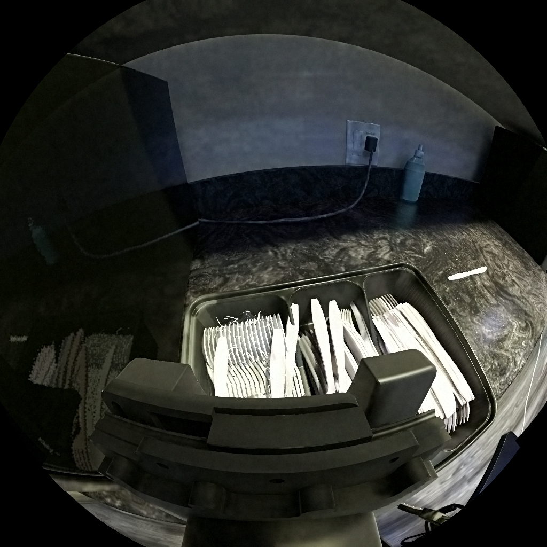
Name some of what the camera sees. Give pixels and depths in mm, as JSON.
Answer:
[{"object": "white forks", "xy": [336, 322], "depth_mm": 214}, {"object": "white fork", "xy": [279, 377], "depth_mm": 167}]

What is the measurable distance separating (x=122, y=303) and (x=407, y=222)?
1.975 ft

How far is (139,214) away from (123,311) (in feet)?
0.34

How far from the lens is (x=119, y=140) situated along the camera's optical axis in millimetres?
132

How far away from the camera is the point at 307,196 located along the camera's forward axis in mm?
541

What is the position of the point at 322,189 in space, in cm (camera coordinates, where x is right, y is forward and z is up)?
(13.5, 53.4, 23.1)

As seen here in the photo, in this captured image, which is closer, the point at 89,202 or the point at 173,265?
the point at 89,202

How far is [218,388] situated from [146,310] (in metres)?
0.10

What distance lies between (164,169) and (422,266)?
1.604ft

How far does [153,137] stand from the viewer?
20.8 cm

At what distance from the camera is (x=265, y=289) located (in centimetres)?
23.3

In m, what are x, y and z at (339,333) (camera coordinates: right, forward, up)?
(0.068, 0.202, -0.062)

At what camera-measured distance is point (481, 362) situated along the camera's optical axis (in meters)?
0.18

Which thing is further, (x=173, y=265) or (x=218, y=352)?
(x=173, y=265)

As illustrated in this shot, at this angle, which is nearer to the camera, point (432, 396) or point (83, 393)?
point (83, 393)

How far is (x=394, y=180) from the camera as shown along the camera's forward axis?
540 mm

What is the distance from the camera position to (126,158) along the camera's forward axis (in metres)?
0.15

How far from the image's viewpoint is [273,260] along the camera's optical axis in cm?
37.3
